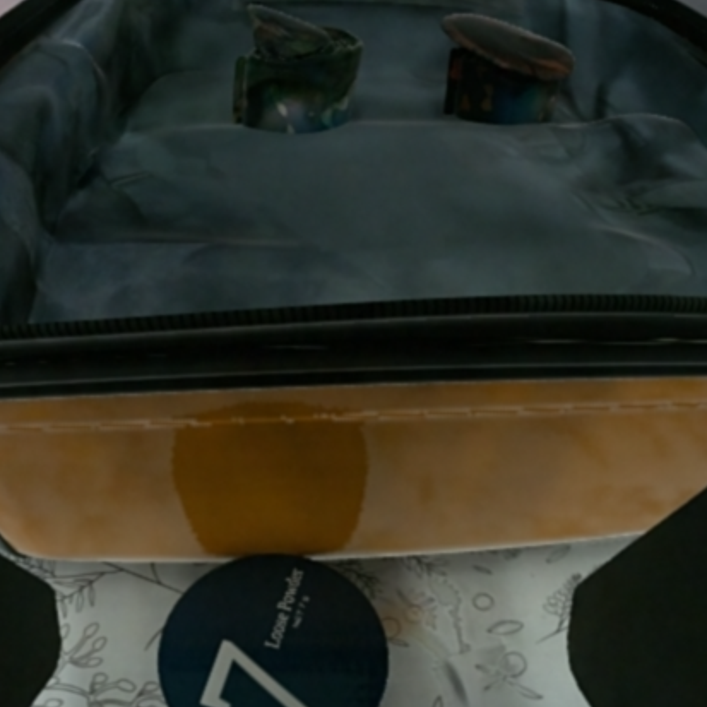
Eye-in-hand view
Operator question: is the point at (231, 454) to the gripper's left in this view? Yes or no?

yes

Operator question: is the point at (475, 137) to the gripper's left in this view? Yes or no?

no

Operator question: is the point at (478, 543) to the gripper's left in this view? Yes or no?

no

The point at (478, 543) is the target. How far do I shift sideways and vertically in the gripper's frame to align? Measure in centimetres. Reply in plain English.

To center the point at (478, 543) on the tool axis, the gripper moves 4.8 centimetres right and 3.5 centimetres down.

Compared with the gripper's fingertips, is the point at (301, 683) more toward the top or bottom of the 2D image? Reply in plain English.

The point at (301, 683) is nearer the bottom of the 2D image than the gripper's fingertips.

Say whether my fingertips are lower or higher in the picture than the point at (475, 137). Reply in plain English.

The fingertips are lower in the picture.

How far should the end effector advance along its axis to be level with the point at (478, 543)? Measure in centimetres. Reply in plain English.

Along the tool axis, the point at (478, 543) sits beyond the tool tip by 8.4 centimetres.

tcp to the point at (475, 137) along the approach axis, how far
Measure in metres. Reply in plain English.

The fingertips would come level with the point at (475, 137) after a forward move of 0.286 metres.

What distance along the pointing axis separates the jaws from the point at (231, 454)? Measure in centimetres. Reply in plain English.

Along the tool axis, the point at (231, 454) sits beyond the tool tip by 4.9 centimetres.

